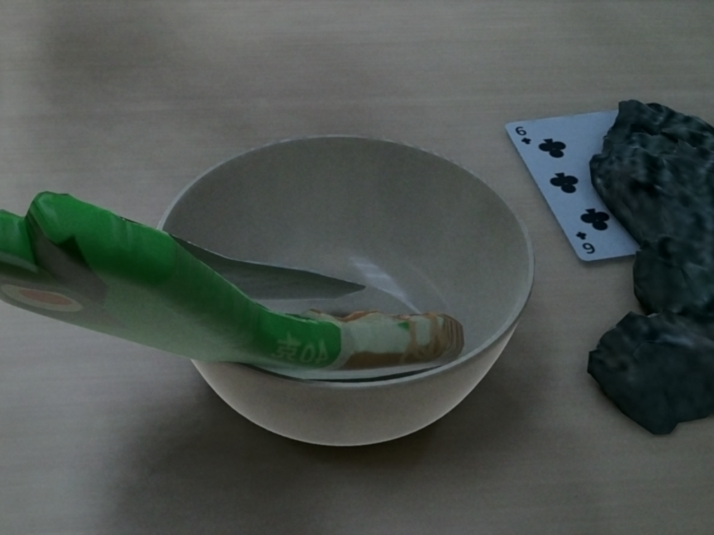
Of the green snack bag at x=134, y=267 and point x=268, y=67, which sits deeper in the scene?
Point x=268, y=67.
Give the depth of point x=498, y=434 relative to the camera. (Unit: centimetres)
~40.0 cm.
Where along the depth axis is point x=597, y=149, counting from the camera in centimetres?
~51.0 cm.
